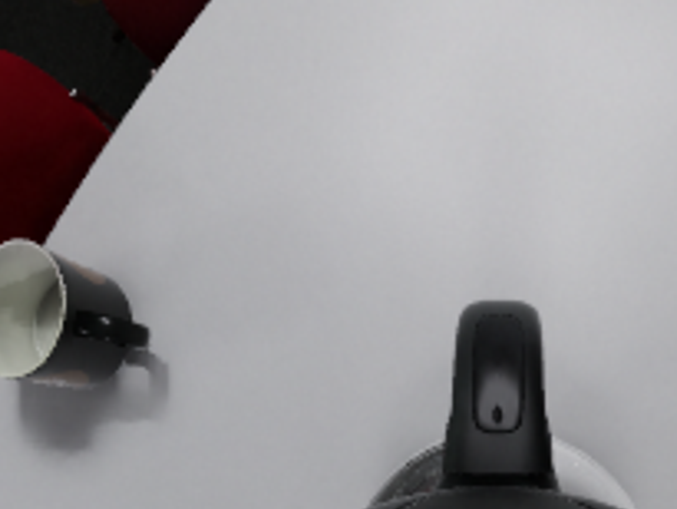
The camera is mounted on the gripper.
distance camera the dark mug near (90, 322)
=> Approx. 42.2 cm.
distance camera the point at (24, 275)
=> Approx. 48.2 cm.
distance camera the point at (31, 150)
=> Approx. 64.0 cm.
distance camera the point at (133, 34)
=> Approx. 61.2 cm.
